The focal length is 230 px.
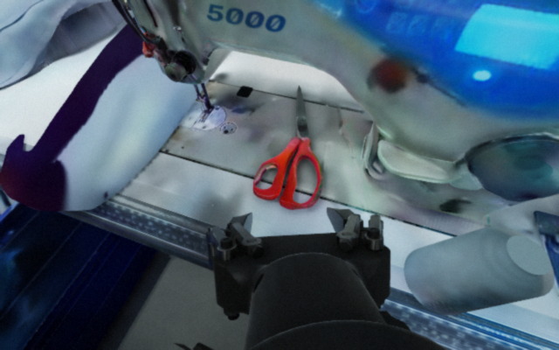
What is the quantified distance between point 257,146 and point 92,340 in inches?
37.15

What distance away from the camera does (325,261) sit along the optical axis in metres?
0.086

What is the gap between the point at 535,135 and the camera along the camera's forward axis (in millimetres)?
152

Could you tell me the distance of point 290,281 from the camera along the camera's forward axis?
0.247ft

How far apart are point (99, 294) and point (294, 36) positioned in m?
0.956

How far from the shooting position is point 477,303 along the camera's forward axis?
0.173m

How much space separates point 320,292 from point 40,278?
0.798 metres

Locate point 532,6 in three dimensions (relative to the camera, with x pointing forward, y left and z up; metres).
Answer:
(0.127, -0.142, 0.094)

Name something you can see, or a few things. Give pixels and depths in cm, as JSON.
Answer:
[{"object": "red handled scissors", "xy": [303, 134], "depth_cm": 34.1}, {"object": "pale thread cone", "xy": [490, 272], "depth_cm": 15.1}]

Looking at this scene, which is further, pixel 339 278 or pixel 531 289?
pixel 531 289

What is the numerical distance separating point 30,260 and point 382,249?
2.495ft

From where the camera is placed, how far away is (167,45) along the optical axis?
0.819 ft

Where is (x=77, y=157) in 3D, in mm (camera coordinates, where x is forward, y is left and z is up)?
(332, 297, 26)

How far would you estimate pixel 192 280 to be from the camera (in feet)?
2.191

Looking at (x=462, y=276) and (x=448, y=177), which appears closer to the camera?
(x=462, y=276)

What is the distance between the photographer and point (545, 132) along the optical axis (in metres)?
0.150

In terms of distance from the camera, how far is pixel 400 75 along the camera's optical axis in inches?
6.40

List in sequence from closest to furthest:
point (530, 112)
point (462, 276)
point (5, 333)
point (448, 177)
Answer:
point (530, 112)
point (462, 276)
point (448, 177)
point (5, 333)
